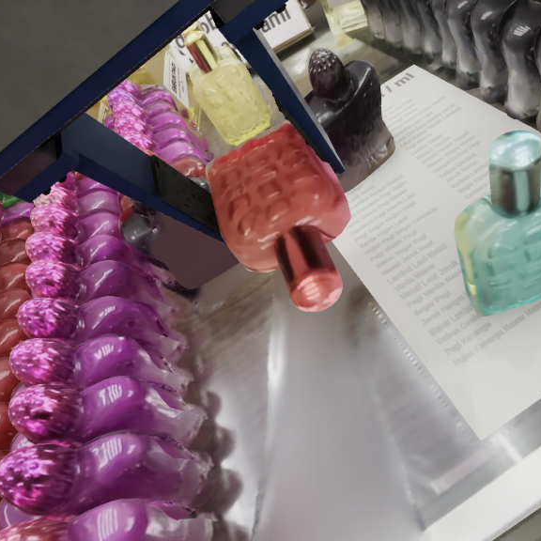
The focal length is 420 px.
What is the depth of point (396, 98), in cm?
41.4
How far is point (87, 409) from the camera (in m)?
0.207
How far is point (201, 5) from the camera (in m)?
0.112
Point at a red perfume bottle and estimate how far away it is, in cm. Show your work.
Position in the image: (294, 197)
Edges: (233, 253), (344, 193)
Apparent size = sqrt((344 - 233)**2 + (253 - 193)**2) = 126 px
True size ~ 5.6 cm
Distance = focal length * true size / apparent size = 420 * 5.6 / 126 = 18.7 cm
